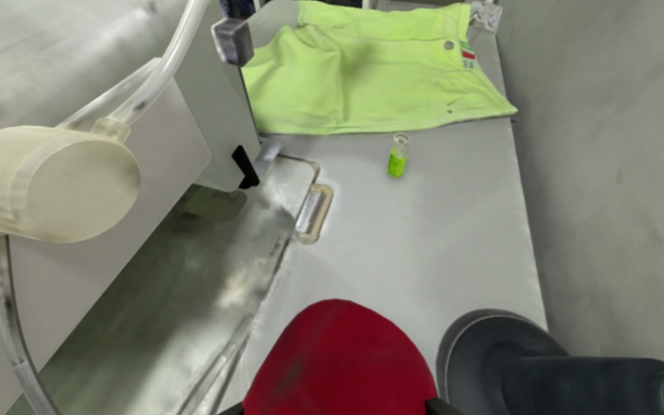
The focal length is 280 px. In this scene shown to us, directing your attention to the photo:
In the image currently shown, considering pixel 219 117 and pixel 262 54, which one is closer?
pixel 219 117

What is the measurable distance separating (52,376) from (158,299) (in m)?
0.08

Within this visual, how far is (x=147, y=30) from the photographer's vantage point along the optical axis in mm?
130

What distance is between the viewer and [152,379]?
22.8 cm

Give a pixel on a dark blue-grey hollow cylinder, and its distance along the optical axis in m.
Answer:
[652,407], 0.112 m

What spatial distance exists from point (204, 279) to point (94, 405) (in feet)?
0.34

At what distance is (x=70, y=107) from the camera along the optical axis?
109mm

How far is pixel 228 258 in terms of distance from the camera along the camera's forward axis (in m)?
0.28

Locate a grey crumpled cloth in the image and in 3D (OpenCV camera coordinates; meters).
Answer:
(492, 11), at (0.359, -0.437, 0.560)

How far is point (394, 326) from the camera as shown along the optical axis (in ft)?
0.26

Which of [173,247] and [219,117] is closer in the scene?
[219,117]

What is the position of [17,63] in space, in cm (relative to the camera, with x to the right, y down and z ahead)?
(-10.0, -4.7, 9.5)

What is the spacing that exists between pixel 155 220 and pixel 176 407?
14.9 cm

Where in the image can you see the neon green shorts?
(303, 62)

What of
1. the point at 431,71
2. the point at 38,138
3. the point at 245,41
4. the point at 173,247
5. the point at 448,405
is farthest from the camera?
the point at 431,71

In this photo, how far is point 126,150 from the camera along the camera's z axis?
10.2 cm

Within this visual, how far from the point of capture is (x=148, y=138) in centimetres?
14.0

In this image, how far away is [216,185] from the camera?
0.23 metres

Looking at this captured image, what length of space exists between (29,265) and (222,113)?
13.3 cm

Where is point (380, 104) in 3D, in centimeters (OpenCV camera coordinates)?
(7.7, -16.2, 41.5)
